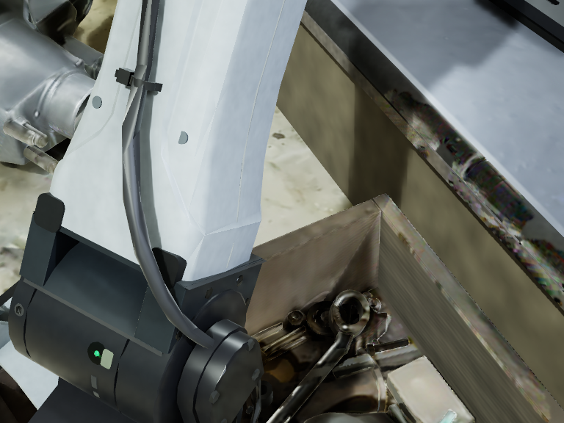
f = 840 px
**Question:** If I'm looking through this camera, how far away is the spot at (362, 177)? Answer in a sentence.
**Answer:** Seen from the camera, the spot at (362, 177) lies at a depth of 26.3 inches.

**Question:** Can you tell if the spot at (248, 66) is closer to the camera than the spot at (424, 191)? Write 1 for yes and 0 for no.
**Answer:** 1

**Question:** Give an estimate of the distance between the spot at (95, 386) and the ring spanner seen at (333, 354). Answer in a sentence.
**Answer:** Taking depth into account, the spot at (95, 386) and the ring spanner seen at (333, 354) are 11.0 inches apart.

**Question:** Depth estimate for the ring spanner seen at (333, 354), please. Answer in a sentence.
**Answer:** The range from the camera to the ring spanner seen at (333, 354) is 21.4 inches.

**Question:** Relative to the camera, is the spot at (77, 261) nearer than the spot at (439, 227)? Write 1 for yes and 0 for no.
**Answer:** 1

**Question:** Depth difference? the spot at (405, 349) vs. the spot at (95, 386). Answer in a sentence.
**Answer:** Relative to the camera, the spot at (405, 349) is deeper than the spot at (95, 386) by 11.4 inches.

